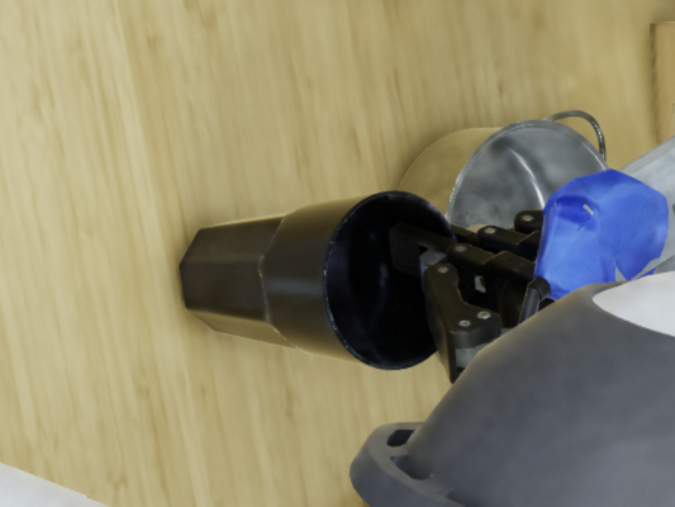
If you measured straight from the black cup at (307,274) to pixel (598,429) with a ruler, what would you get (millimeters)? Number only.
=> 625
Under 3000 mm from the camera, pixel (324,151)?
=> yes
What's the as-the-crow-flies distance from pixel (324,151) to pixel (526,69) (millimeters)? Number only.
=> 138
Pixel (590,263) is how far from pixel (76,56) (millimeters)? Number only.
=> 318
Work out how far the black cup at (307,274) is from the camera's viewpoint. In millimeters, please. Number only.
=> 1006
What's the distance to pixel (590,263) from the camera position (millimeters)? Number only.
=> 854
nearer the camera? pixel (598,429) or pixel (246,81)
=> pixel (598,429)
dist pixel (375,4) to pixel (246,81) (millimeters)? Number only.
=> 88
